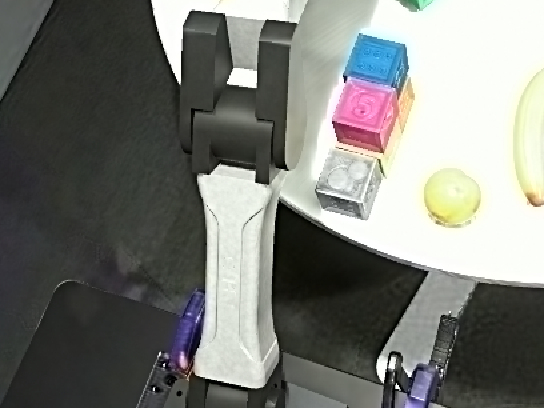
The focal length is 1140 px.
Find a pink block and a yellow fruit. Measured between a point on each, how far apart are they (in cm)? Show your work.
Pink block: pixel (360, 102), depth ≈ 120.5 cm
Yellow fruit: pixel (452, 187), depth ≈ 119.5 cm
Difference in the image plane ≈ 13.1 cm
Depth difference = 120.5 − 119.5 = 1.0 cm
Straight-line distance = √(difference in the image plane² + depth difference²) = √(13.1² + 1.0²) = 13.1 cm
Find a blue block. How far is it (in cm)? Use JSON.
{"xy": [386, 56], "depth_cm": 122.7}
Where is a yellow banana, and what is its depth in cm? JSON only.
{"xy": [540, 90], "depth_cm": 125.0}
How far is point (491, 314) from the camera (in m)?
1.914
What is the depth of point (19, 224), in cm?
214.8
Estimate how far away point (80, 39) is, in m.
2.329
